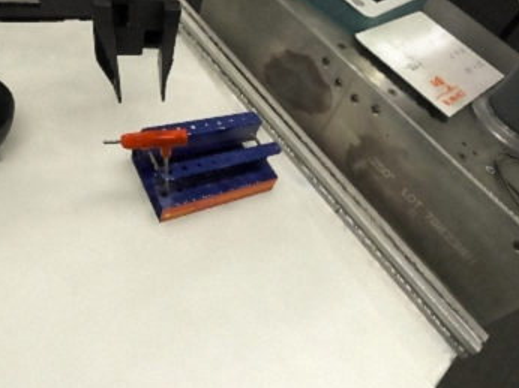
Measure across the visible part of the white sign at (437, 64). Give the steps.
Real size ≈ 19.9 cm
Endpoints: (388, 22), (475, 97)
Size in the image = √((475 − 388)² + (97 − 22)²) = 115 px
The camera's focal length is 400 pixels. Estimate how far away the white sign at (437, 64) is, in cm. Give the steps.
Depth = focal length × real size / size in the image = 400 × 19.9 / 115 = 69.2 cm
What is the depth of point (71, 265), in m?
0.48
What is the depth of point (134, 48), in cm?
54.9
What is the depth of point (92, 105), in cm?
65.3
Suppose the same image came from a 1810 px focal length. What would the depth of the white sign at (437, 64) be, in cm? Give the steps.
Depth = focal length × real size / size in the image = 1810 × 19.9 / 115 = 313.2 cm
